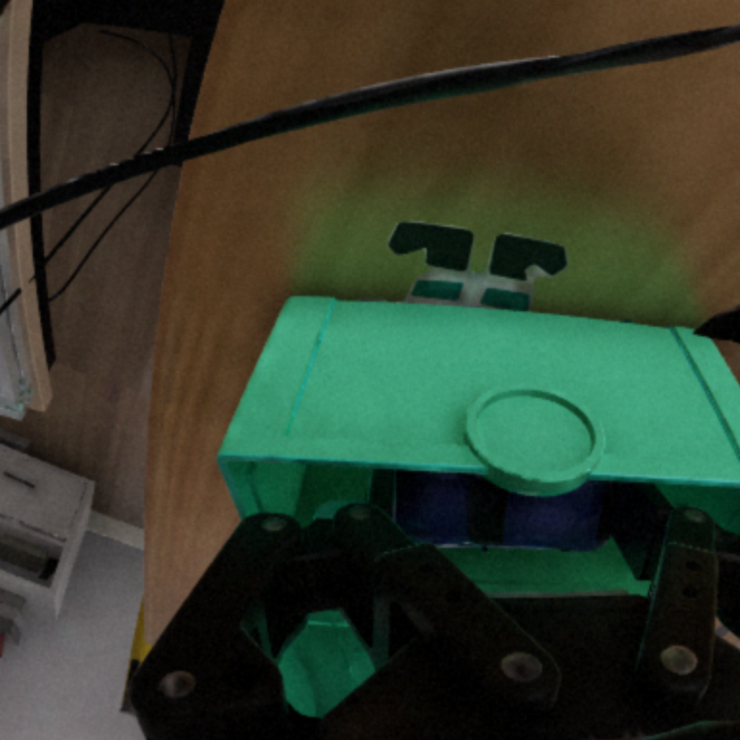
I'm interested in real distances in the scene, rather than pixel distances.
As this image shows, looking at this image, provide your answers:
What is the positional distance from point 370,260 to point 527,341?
47 mm

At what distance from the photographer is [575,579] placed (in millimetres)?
165

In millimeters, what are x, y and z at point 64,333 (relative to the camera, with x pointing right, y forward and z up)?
(-896, 1468, 137)

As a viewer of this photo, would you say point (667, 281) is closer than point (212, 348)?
Yes

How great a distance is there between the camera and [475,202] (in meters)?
0.134

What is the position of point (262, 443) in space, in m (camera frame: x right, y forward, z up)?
(-0.023, 0.117, -0.015)

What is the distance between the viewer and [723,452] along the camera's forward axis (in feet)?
0.378

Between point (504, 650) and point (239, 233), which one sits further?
point (239, 233)

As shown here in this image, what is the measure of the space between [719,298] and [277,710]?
0.515 ft

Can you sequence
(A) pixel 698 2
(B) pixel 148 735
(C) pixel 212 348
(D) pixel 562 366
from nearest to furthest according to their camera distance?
1. (B) pixel 148 735
2. (A) pixel 698 2
3. (D) pixel 562 366
4. (C) pixel 212 348

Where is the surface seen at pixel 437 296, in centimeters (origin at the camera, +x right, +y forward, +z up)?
(1.9, 15.6, 2.1)

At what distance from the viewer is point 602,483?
13.9 centimetres

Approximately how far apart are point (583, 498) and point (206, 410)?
0.135 m

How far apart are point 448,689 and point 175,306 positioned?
0.448ft

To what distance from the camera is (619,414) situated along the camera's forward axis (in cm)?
12.4

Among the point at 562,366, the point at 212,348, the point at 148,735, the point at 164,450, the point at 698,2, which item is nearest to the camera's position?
the point at 148,735

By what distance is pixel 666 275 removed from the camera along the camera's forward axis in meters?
0.141

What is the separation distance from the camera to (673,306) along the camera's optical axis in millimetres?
148

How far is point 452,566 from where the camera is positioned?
0.296ft

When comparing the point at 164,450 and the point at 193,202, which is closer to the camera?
the point at 193,202

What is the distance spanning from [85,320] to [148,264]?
0.312m

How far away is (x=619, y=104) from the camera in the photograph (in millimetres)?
109

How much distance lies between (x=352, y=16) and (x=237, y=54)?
1.05 inches
